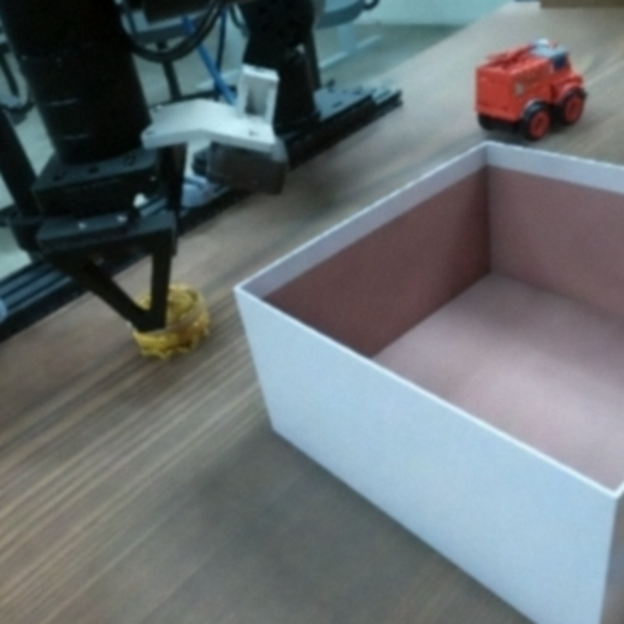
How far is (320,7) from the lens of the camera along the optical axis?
61.4 centimetres

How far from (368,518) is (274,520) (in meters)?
0.044

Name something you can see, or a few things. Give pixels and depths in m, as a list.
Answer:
- red toy vehicle (525, 72): 0.581 m

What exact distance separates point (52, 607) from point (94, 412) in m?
0.129

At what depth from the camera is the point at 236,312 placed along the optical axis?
47.0cm

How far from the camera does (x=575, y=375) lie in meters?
0.358

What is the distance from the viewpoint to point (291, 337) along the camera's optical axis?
293 mm

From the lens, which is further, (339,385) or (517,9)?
(517,9)

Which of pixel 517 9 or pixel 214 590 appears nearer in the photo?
pixel 214 590

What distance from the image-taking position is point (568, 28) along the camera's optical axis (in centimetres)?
88.9

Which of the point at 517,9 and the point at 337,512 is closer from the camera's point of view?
the point at 337,512

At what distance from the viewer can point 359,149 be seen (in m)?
0.673

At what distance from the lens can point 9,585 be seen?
312 millimetres

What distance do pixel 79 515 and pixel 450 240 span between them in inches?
10.09

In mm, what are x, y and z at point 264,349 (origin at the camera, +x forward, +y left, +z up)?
(322, 23, -18)

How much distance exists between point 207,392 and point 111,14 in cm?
20.8

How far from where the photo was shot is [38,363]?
1.510 feet

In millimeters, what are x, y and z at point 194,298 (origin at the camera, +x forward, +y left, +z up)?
(452, 78, 9)
